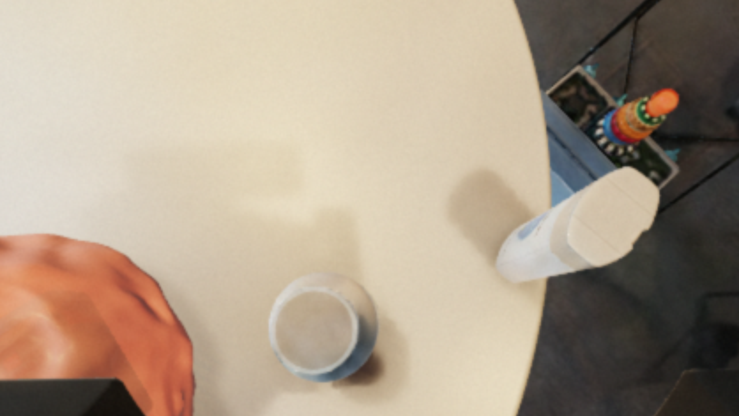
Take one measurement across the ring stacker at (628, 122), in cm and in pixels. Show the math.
Real size ≈ 18.5 cm
Edge pixels: (602, 149), (663, 88)
Size in pixels = sqrt((663 - 602)^2 + (149 - 88)^2) = 86 px
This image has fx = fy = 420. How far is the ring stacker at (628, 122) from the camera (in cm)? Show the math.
Distance from the camera = focal length * real size / size in pixels = 420 * 18.5 / 86 = 90.3 cm
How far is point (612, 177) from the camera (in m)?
0.18
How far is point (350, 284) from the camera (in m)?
0.21
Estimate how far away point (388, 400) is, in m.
0.28
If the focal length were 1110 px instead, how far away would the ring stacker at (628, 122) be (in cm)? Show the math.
Distance from the camera = focal length * real size / size in pixels = 1110 * 18.5 / 86 = 238.8 cm
